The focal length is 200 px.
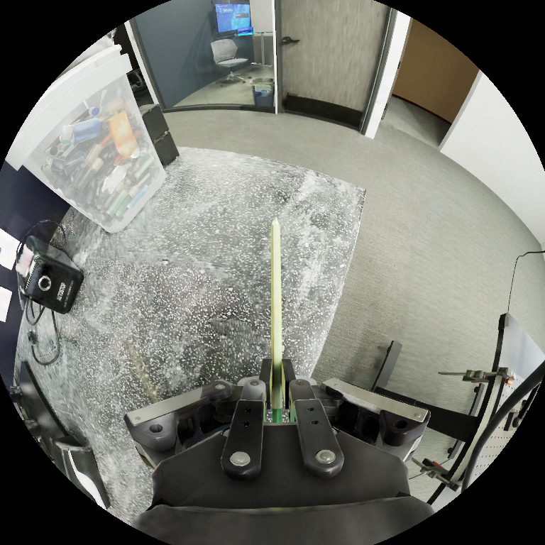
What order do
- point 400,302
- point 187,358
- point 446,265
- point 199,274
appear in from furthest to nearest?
point 446,265 > point 400,302 > point 199,274 > point 187,358

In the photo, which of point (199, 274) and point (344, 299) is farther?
point (344, 299)

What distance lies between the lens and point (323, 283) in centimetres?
21.7

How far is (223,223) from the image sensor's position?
248mm

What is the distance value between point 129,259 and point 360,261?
46.69 inches

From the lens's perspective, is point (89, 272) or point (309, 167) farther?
point (309, 167)

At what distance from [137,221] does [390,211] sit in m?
1.557

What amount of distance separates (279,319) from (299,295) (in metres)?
0.069

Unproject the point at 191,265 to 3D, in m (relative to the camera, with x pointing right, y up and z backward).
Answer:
(-0.099, 0.009, -0.230)

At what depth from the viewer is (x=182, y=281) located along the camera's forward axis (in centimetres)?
22.3

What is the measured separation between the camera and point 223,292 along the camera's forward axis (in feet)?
0.711

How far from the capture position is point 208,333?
0.660 feet

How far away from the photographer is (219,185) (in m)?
0.274

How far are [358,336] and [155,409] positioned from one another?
43.99 inches

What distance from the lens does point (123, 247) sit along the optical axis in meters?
0.244

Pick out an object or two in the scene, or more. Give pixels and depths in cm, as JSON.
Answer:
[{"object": "black electric pencil sharpener", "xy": [50, 279], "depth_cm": 15.9}]

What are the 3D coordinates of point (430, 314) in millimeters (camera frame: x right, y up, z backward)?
(1039, -278, -1012)

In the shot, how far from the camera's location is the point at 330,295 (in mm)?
212
